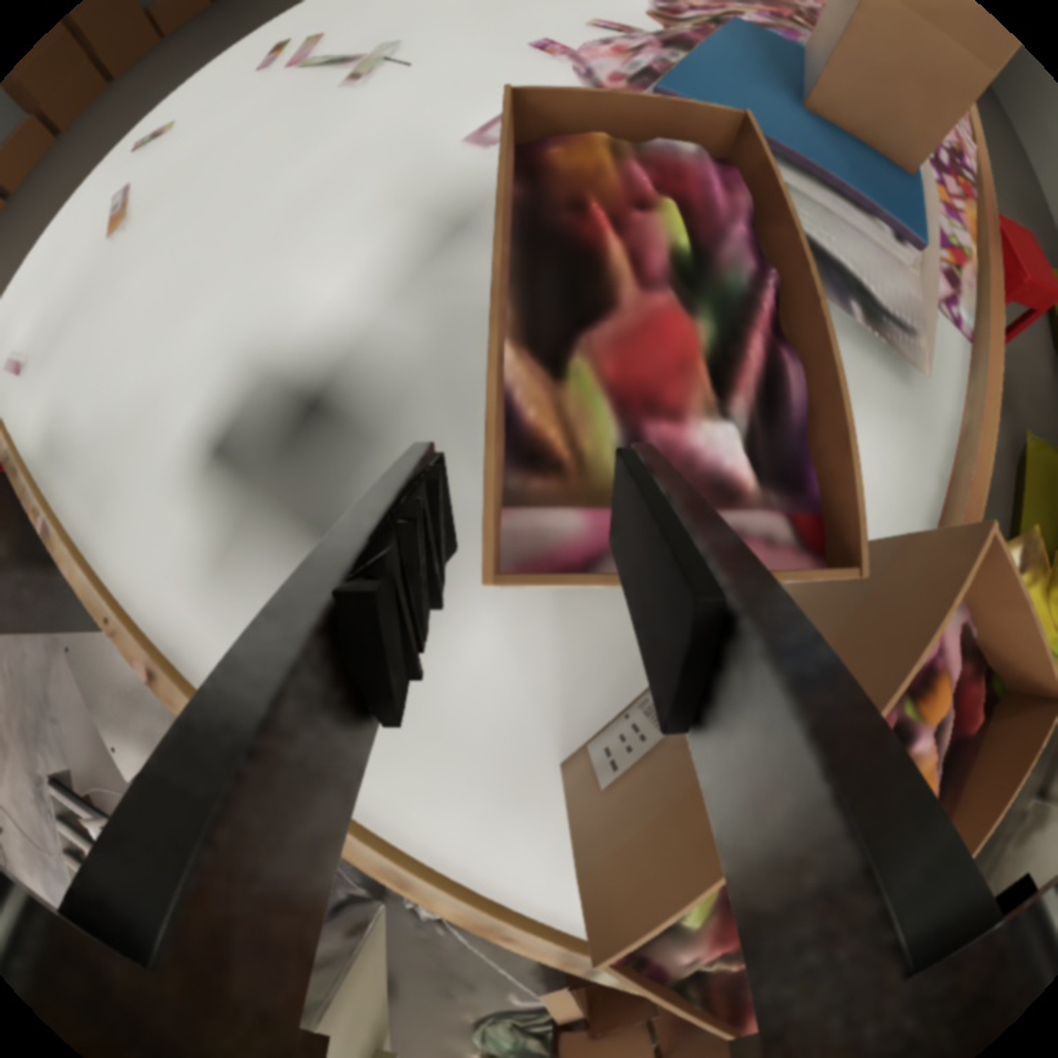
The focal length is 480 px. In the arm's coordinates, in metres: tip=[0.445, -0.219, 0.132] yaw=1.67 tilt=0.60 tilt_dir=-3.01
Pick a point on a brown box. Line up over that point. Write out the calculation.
Brown box: pixel (842, 97)
Spot straight below the gripper: (535, 526)
Error right in the picture ≈ 0.227 m
Error up in the picture ≈ 0.325 m
Picture right, in the arm's axes = (cos(yaw), sin(yaw)) = (cos(1.67), sin(1.67)) = (-0.099, 0.995)
Picture up, in the arm's axes = (-sin(yaw), cos(yaw)) = (-0.995, -0.099)
Move = error right * picture right + error up * picture up = 0.227 * (-0.099, 0.995) + 0.325 * (-0.995, -0.099) = (-0.346, 0.194) m
Goal = tip + move = (0.445, -0.219) + (-0.346, 0.194) = (0.099, -0.025) m
Length of the move = sqrt((-0.346)^2 + 0.194^2) = 0.397 m
Lined up already (within 0.02 m)? 0.397 >= 0.02, so no
